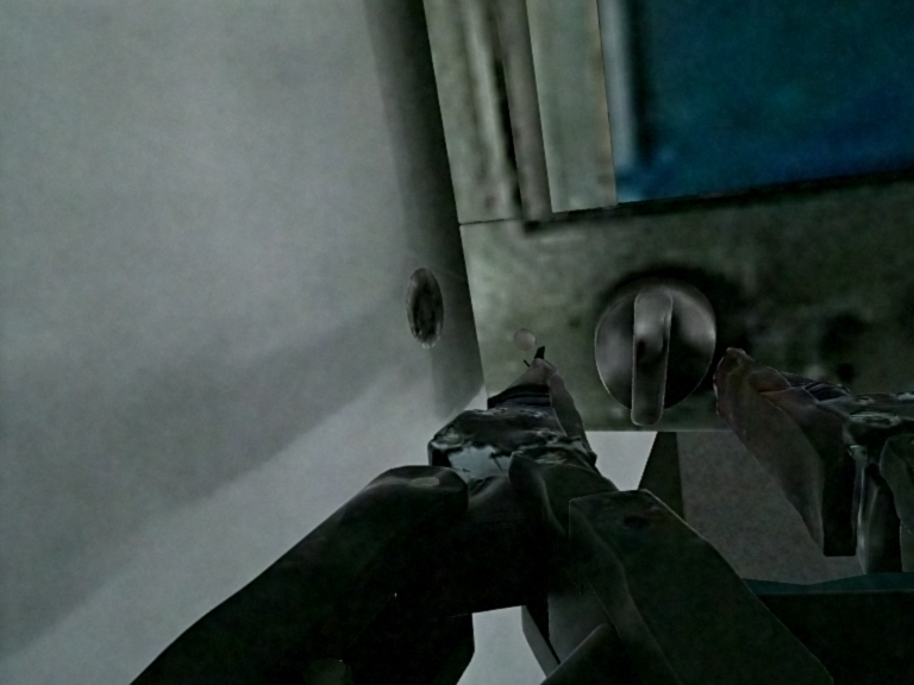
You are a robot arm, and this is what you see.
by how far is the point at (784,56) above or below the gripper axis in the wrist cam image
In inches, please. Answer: In the end effector frame, the vertical misalignment between the approach axis and the point at (784,56) is 3 inches up.
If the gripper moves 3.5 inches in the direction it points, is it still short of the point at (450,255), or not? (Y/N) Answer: N
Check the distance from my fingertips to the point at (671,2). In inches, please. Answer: The point at (671,2) sits 4 inches from the gripper's fingertips.
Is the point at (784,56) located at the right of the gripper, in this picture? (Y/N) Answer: Y
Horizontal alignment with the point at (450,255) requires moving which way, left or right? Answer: Horizontally, the point at (450,255) is offset from the gripper to the left.
